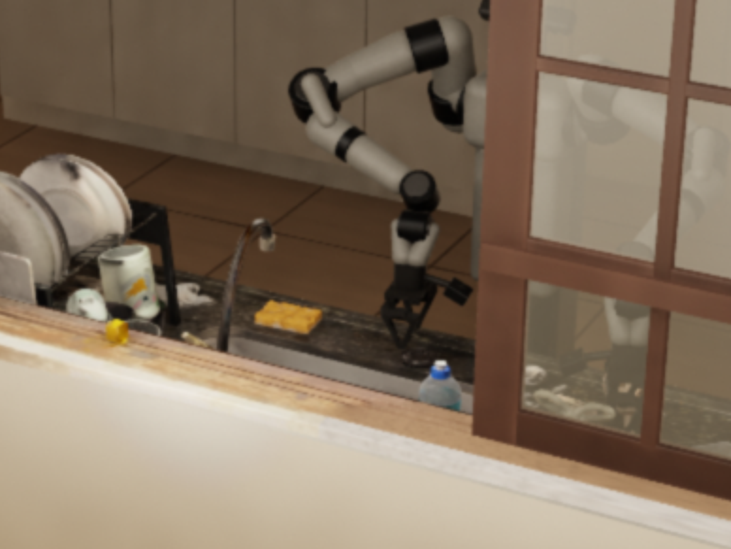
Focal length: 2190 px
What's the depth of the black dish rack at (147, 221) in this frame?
~3.91 m
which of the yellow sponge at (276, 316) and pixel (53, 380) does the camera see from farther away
The yellow sponge at (276, 316)
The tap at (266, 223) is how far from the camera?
~3.47 m
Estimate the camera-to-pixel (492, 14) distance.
~2.91 m
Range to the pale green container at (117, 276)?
~3.74 m
